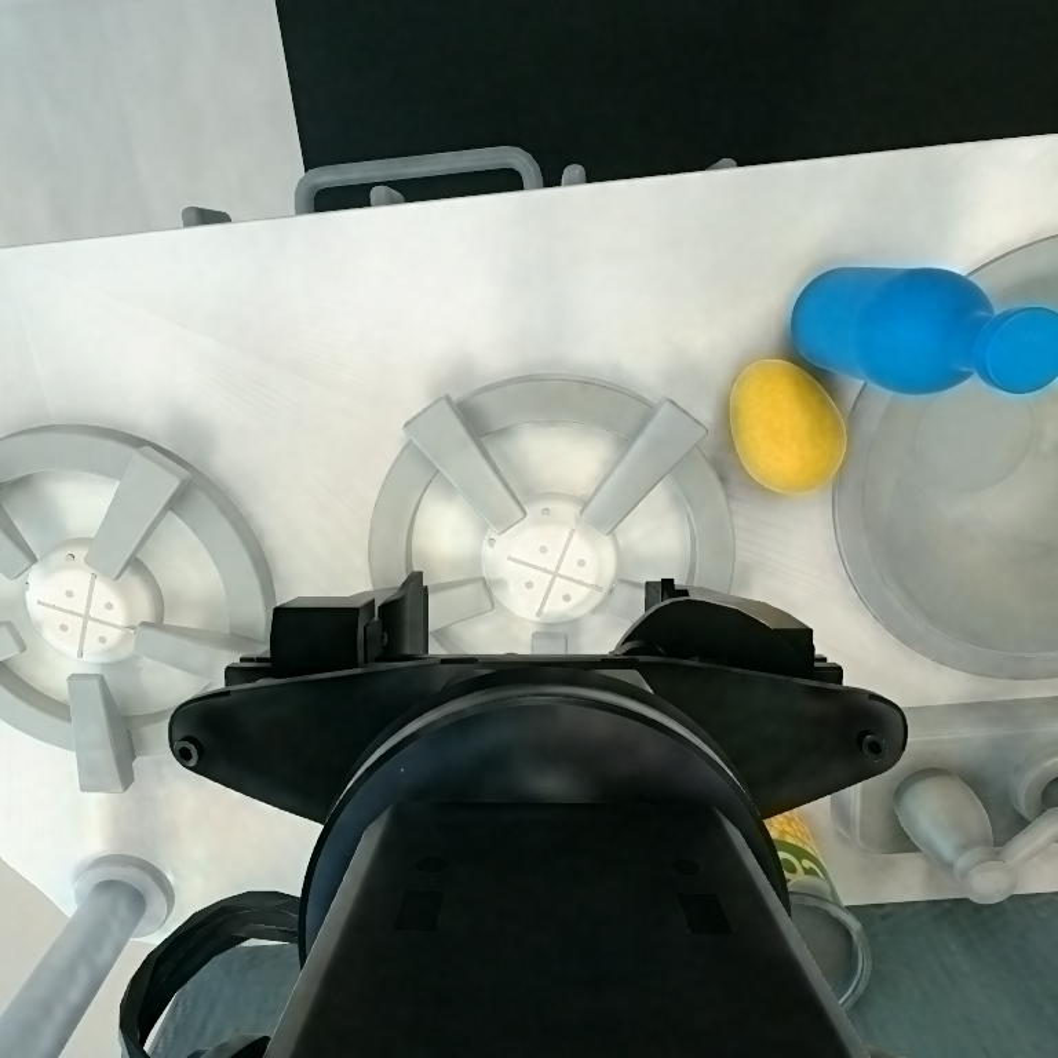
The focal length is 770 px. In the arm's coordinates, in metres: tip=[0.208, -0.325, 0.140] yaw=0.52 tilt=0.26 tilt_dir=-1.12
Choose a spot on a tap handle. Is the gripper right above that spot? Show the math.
Tap handle: pixel (966, 835)
Where the gripper would land: (537, 504)
Error right in the image ≈ 0.147 m
Error up in the image ≈ -0.108 m
Image right, in the arm's axes = (cos(yaw), sin(yaw)) = (cos(0.52), sin(0.52)) = (0.868, 0.497)
Image up, in the arm's axes = (-sin(yaw), cos(yaw)) = (-0.497, 0.868)
Move = error right × image right + error up × image up = 0.147 × (0.868, 0.497) + (-0.108) × (-0.497, 0.868) = (0.181, -0.021) m
New position = tip + move = (0.208, -0.325) + (0.181, -0.021) = (0.389, -0.346) m
Distance to move = √(0.181² + (-0.021)²) = 0.182 m
Lined up (within 0.02 m)? 0.182 ≥ 0.02, so no
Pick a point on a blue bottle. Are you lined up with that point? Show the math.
Blue bottle: pixel (904, 318)
Where the gripper would land: (537, 504)
Error right in the image ≈ 0.088 m
Error up in the image ≈ 0.065 m
Image right, in the arm's axes = (cos(yaw), sin(yaw)) = (cos(0.52), sin(0.52)) = (0.868, 0.497)
Image up, in the arm's axes = (-sin(yaw), cos(yaw)) = (-0.497, 0.868)
Move = error right × image right + error up × image up = 0.088 × (0.868, 0.497) + 0.065 × (-0.497, 0.868) = (0.044, 0.100) m
New position = tip + move = (0.208, -0.325) + (0.044, 0.100) = (0.252, -0.225) m
Distance to move = √(0.044² + 0.100²) = 0.109 m
Lined up (within 0.02 m)? 0.109 ≥ 0.02, so no
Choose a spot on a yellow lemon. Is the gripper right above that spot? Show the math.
Yellow lemon: pixel (803, 440)
Where the gripper would land: (537, 504)
Error right in the image ≈ 0.080 m
Error up in the image ≈ 0.027 m
Image right, in the arm's axes = (cos(yaw), sin(yaw)) = (cos(0.52), sin(0.52)) = (0.868, 0.497)
Image up, in the arm's axes = (-sin(yaw), cos(yaw)) = (-0.497, 0.868)
Move = error right × image right + error up × image up = 0.080 × (0.868, 0.497) + 0.027 × (-0.497, 0.868) = (0.056, 0.063) m
New position = tip + move = (0.208, -0.325) + (0.056, 0.063) = (0.264, -0.262) m
Distance to move = √(0.056² + 0.063²) = 0.084 m
Lined up (within 0.02 m)? 0.084 ≥ 0.02, so no
